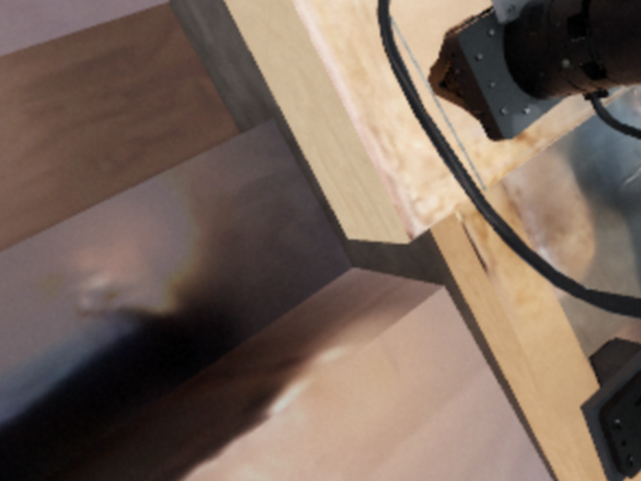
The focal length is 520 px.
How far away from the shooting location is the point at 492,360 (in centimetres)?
63.5

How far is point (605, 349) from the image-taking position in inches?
21.10

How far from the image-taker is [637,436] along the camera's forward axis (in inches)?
17.62

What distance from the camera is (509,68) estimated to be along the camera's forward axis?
259 millimetres

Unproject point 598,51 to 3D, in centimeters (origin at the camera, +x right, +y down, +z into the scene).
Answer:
(12.7, -8.4, 20.6)

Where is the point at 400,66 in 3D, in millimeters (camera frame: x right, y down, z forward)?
(41, -81, 231)

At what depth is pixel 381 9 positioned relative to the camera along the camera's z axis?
9.40 inches

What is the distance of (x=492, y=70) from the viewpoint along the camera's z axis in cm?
25.7

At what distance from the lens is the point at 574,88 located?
0.237 metres

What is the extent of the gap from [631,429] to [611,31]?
391 mm

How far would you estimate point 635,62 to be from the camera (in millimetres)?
196

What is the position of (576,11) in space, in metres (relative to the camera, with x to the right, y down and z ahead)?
(0.120, -0.104, 0.210)

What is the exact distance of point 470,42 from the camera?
0.251m
